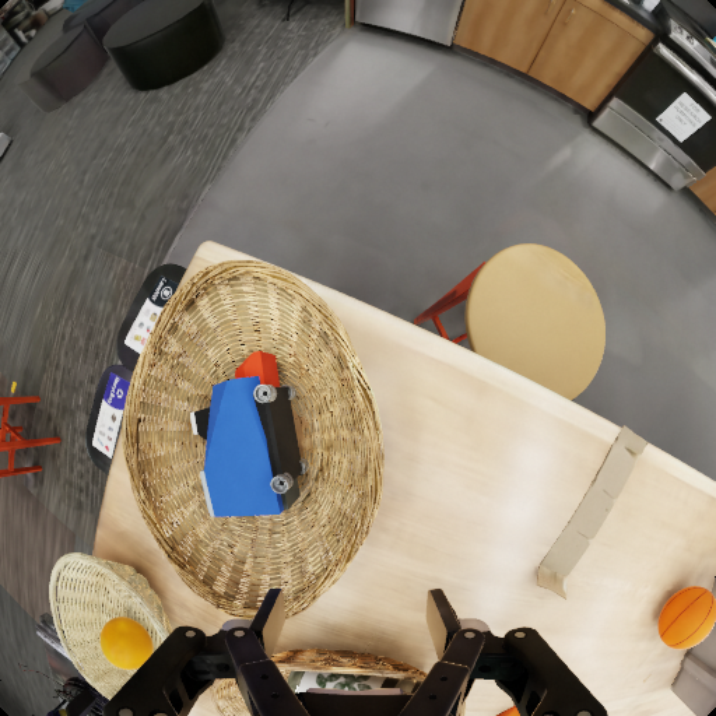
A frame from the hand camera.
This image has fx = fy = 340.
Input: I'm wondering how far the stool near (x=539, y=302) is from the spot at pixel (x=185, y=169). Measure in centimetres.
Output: approximately 160.6 centimeters
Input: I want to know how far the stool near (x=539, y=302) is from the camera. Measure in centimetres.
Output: approximately 60.1 centimeters
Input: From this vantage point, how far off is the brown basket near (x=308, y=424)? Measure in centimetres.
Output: approximately 25.5 centimeters
